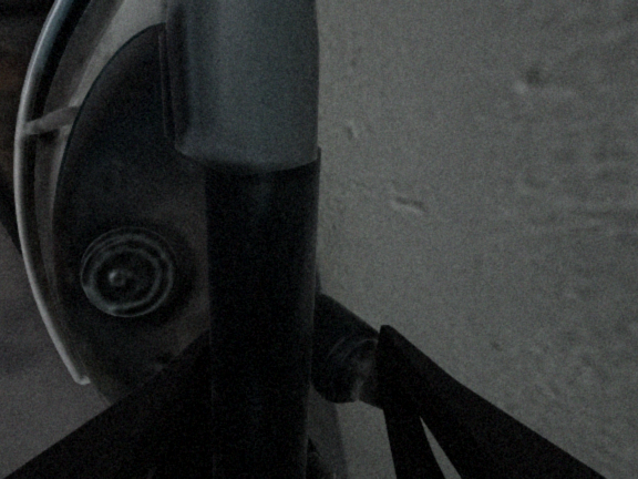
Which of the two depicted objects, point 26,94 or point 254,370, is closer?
point 254,370

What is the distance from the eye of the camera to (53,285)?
14.9cm

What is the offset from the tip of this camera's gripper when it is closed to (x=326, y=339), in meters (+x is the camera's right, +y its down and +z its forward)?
(0.009, 0.002, 0.010)

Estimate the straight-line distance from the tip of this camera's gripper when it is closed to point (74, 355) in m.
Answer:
0.140

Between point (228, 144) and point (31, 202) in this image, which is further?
point (31, 202)

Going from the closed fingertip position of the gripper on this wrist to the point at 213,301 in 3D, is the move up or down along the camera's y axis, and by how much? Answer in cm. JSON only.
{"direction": "up", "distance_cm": 1.9}

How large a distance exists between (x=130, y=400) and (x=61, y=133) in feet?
0.382

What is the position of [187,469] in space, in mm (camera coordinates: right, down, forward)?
(-34, 59, 85)

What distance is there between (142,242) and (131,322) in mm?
37

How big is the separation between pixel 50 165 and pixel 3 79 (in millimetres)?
42

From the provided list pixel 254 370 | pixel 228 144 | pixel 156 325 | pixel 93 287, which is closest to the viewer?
pixel 228 144

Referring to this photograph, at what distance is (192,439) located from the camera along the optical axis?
0.292 ft

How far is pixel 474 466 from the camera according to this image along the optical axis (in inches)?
2.29

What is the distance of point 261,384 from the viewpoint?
80 millimetres

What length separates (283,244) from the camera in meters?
0.072

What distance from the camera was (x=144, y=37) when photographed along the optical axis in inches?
4.03

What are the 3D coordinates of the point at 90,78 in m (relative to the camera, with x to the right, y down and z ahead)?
(-0.085, -0.060, 0.119)

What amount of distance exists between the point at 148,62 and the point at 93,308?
8.4cm

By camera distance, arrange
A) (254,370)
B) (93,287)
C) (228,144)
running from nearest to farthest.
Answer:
(228,144) → (254,370) → (93,287)

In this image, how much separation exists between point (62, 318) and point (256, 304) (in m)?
0.140

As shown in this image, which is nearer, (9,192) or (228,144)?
(228,144)

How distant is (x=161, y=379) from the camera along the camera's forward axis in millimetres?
74

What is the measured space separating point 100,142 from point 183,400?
82 millimetres

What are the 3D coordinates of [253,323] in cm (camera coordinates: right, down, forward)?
(-1.5, 1.9, 7.5)

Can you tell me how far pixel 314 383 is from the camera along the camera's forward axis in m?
0.122

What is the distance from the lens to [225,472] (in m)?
0.091

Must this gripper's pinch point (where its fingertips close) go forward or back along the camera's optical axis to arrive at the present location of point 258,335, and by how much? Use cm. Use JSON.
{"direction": "back", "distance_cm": 3.6}
